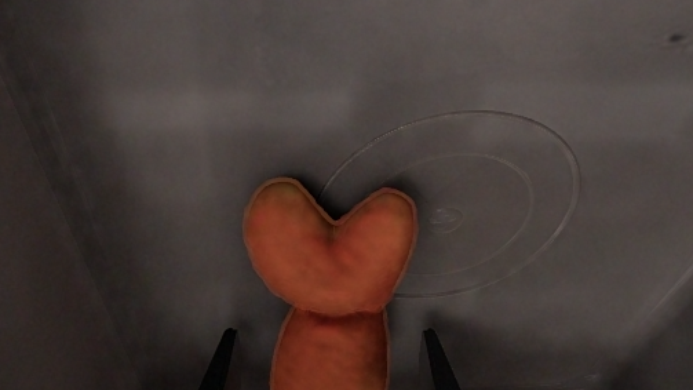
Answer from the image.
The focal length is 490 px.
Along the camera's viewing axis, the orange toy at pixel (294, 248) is 88 mm out.
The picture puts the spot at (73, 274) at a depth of 101 mm.
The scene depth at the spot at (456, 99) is 86 mm.
